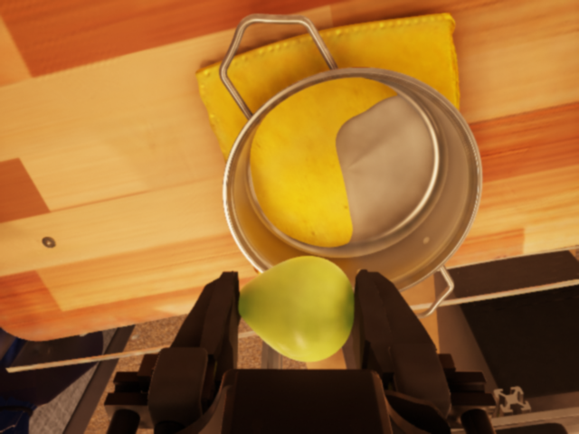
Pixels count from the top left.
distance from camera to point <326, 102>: 18.2 centimeters.
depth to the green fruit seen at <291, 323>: 13.5 centimeters.
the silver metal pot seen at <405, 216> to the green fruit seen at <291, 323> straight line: 9.8 centimeters.
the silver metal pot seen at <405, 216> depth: 21.1 centimeters.
